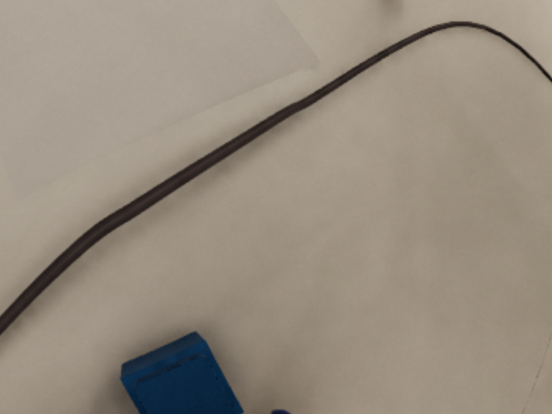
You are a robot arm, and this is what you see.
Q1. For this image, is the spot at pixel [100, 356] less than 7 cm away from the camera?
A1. nope

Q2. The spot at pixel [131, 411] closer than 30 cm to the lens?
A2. yep

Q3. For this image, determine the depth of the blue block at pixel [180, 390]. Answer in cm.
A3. The depth is 10.3 cm.

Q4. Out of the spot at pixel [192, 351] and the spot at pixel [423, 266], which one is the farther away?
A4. The more distant is the spot at pixel [423, 266].

